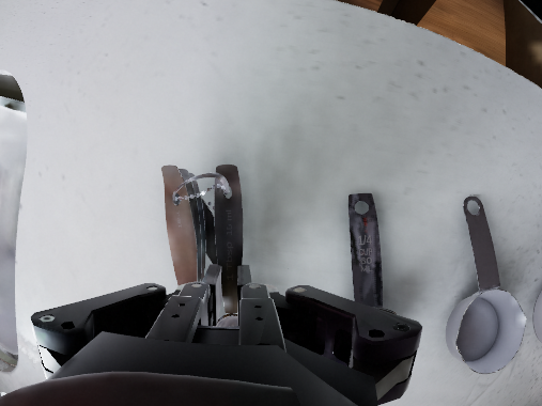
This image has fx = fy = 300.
So how far away from us is the measuring spoons at (x=207, y=237) in this picture? 17.2 centimeters
Work out how far the surface at (x=135, y=47) is from the measuring spoons at (x=207, y=237). 15.4 centimeters
In this photo, does the surface at (x=352, y=222) lie less than 31 centimeters from the point the shot was taken from? True or false? true
depth from camera for the surface at (x=248, y=2) 17.9 centimeters
Compute the depth of the surface at (x=135, y=47) in camera coordinates. 18.9 centimeters
Measured from the camera, is the surface at (x=260, y=191) farther than the surface at (x=130, y=289)? True or false? true
How far away does the surface at (x=159, y=220) sit from the point where this was shot? 19.6 centimeters
What distance separates the surface at (x=434, y=52) from the surface at (x=352, y=222)? 13.2 centimeters
